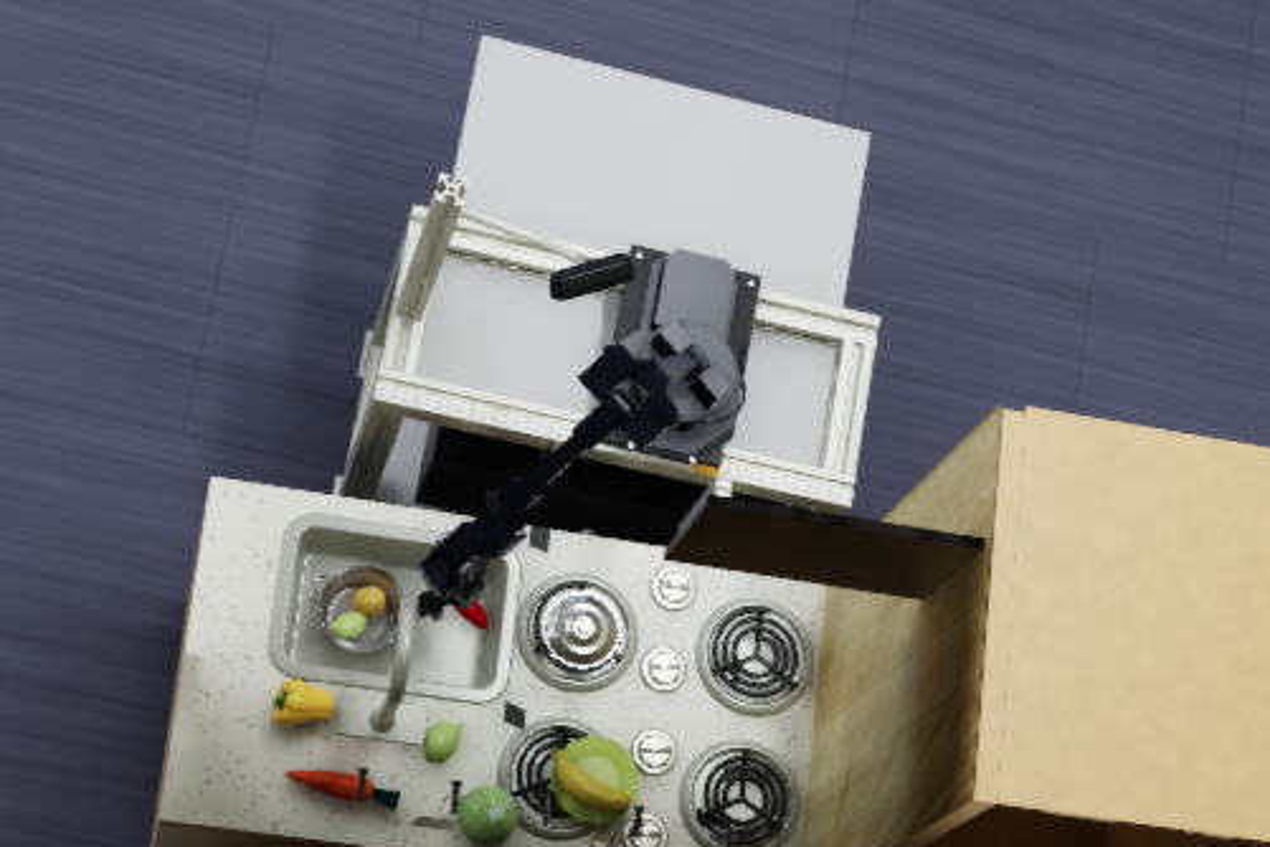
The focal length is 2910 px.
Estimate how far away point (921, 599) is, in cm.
293.3
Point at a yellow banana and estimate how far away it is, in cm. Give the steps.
Position in the image: (589, 792)
Edges: (555, 766), (620, 808)
Apparent size = √((620 - 555)² + (808 - 766)²) = 77 px
Physical size ≈ 8.5 cm
Depth = focal length · physical size / apparent size = 2910 · 8.5 / 77 = 321.2 cm
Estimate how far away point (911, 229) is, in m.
4.144
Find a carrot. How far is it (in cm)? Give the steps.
Position in the image: (333, 787)
Edges: (286, 771), (400, 800)
Apparent size = √((400 - 286)² + (800 - 771)²) = 118 px
Physical size ≈ 12.7 cm
Depth = focal length · physical size / apparent size = 2910 · 12.7 / 118 = 313.2 cm
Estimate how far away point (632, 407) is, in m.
3.012
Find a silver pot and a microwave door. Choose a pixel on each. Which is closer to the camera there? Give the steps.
Silver pot: at (386, 622), depth ≈ 331.2 cm
Microwave door: at (885, 554), depth ≈ 278.9 cm
Depths: 278.9 < 331.2
Closer to the camera: microwave door
